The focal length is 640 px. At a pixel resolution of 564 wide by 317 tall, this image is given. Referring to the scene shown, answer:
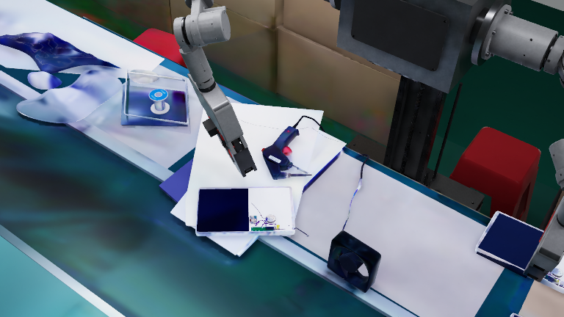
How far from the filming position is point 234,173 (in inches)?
69.01

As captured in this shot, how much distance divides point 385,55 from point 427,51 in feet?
0.392

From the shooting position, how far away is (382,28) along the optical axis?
1.528 meters

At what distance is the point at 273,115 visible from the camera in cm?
193.1

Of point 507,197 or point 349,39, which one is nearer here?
point 349,39

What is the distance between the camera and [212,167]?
1.766m

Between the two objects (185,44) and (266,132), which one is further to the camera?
(266,132)

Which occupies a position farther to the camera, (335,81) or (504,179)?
(335,81)

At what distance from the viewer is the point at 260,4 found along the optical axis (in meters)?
2.920

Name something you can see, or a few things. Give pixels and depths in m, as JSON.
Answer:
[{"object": "cardboard box", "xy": [308, 62], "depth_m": 2.975}, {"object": "rectangular electronic panel", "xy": [236, 206], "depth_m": 1.653}, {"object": "dark blue soldering gun", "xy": [277, 155], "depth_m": 1.767}, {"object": "white sheet", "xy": [328, 146], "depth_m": 1.846}]

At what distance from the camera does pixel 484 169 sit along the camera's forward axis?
2.235 metres

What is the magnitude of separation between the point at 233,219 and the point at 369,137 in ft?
4.926

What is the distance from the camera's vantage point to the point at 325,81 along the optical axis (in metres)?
2.974

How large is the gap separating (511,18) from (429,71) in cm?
21.5

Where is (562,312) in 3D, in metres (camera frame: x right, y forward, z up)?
(0.653, 1.483, -0.359)

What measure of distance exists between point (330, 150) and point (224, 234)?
0.431 metres

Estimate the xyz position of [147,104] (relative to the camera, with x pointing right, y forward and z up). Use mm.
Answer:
(-411, 1956, 165)

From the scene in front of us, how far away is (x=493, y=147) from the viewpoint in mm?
2307
